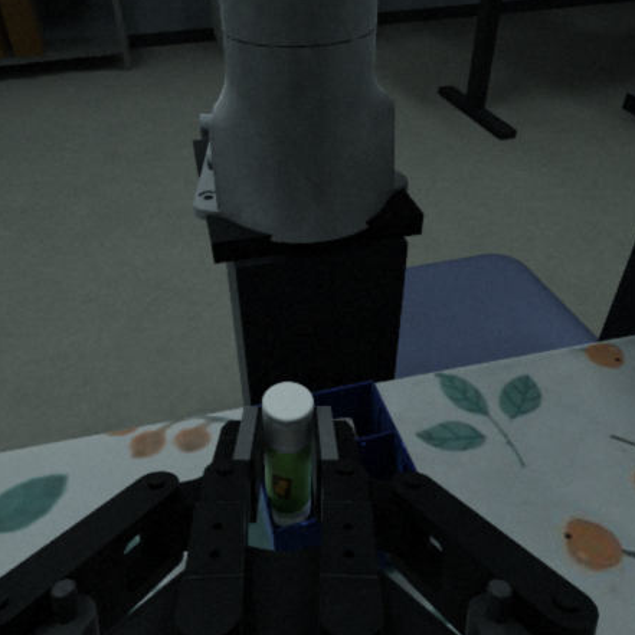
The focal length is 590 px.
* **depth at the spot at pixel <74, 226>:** 191.1 cm.
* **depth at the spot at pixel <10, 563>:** 26.6 cm.
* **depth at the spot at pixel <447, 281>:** 108.0 cm.
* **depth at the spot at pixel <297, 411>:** 19.8 cm.
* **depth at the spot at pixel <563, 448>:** 31.4 cm.
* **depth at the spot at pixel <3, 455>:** 31.2 cm.
